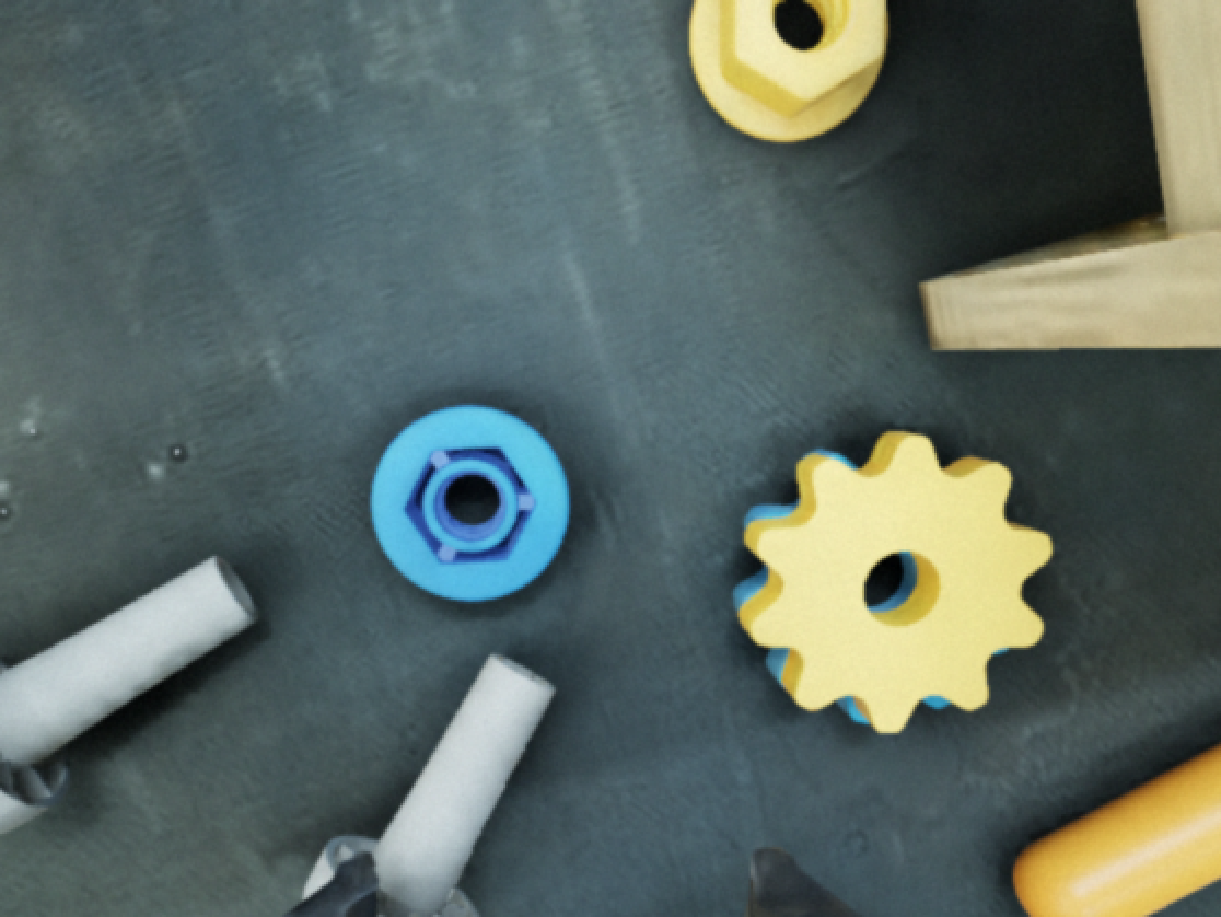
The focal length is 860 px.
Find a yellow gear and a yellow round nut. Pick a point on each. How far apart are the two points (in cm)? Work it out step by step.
Yellow gear: at (876, 651), depth ≈ 15.3 cm
Yellow round nut: at (786, 103), depth ≈ 14.4 cm
Gap across the image ≈ 9.4 cm
Depth gap = 15.3 - 14.4 = 0.9 cm
Total distance = √(gap across the image² + depth gap²) = √(9.4² + 0.9²) = 9.4 cm
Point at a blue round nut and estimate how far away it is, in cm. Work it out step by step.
Pixel: (519, 524)
Opposite edges: (372, 503), (568, 503)
Span in pixels = 568 - 372 = 196 px
True span ≈ 3.4 cm
Depth = focal length · true span / span in pixels = 860 · 3.4 / 196 = 14.9 cm
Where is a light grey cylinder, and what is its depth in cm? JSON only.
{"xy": [1, 729], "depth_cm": 14.4}
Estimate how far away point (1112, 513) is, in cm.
16.9
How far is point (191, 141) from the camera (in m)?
0.150
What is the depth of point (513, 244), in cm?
15.5
